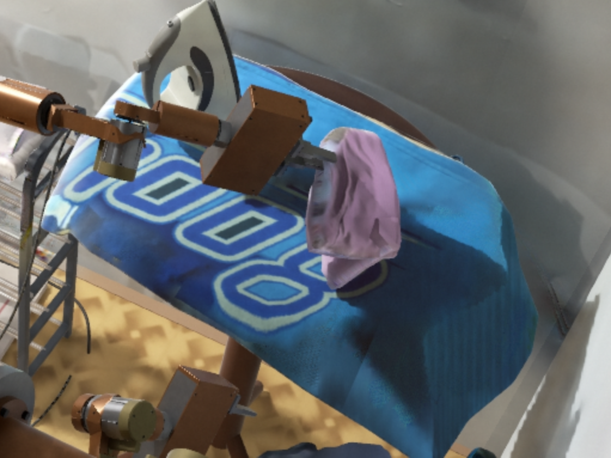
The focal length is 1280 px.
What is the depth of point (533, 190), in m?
2.209
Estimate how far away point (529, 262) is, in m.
2.327
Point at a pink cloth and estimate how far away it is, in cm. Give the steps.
Location: (368, 226)
Edges: (349, 128), (355, 277)
Size in pixels = sqrt((355 - 349)^2 + (277 - 128)^2) = 149 px
Actual size: about 21.3 cm
Depth = focal length * actual size / size in pixels = 1280 * 21.3 / 149 = 183.0 cm
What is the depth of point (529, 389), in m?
2.557
